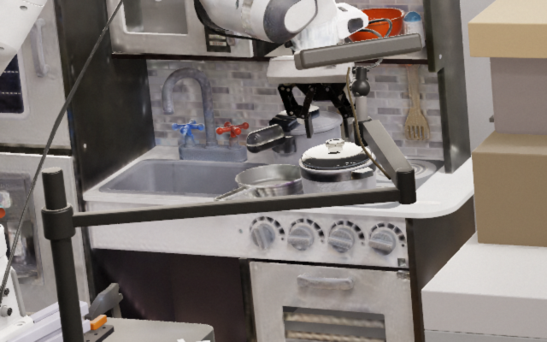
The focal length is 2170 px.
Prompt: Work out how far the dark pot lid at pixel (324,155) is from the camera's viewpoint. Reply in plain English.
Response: The camera depth at the dark pot lid at pixel (324,155) is 3.52 metres.

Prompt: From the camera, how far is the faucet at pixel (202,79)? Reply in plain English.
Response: Judging by eye, the faucet at pixel (202,79) is 3.77 metres from the camera.

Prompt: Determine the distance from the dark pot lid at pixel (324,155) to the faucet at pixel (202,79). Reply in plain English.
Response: The faucet at pixel (202,79) lies at a distance from the dark pot lid at pixel (324,155) of about 0.35 metres.

